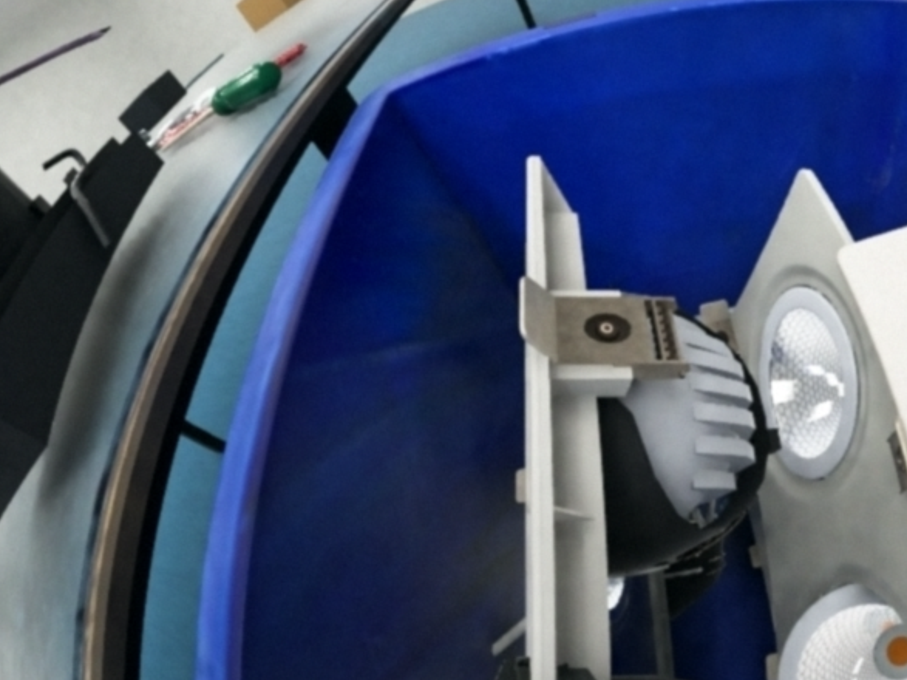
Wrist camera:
> what sideways move puts the gripper in line with the green screwdriver seen at (241, 90)? Tell me briefly.
Approximately 16.5 cm to the left.
> How far is the green screwdriver seen at (241, 90) beyond where the jaws currently end, along the gripper axis? Tell me briefly.
15.7 cm along the approach axis.
> For the green screwdriver seen at (241, 90), give the up-or-down offset from the gripper's boresight in the wrist image. Answer in a sentence.
Moving 19.3 cm up aligns it.
